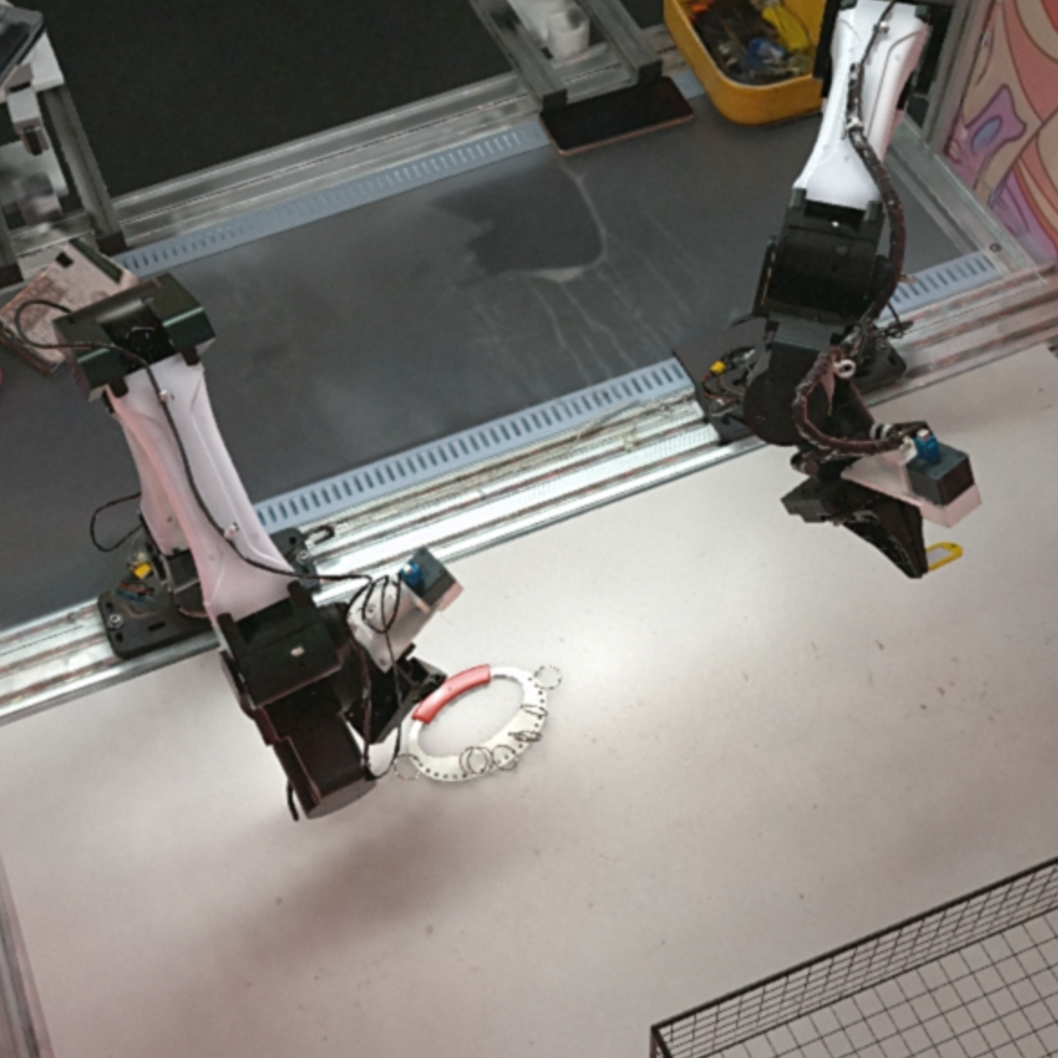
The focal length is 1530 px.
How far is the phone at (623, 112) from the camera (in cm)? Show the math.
Real span ~ 16.6 cm
Edges: (546, 135), (683, 95)
Apparent span = sqrt((683 - 546)**2 + (135 - 95)**2) = 143 px
Distance from the camera = focal length * real span / apparent span = 1530 * 16.6 / 143 = 177.6 cm
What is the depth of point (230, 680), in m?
1.065
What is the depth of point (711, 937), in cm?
121.1
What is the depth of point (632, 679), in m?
1.342
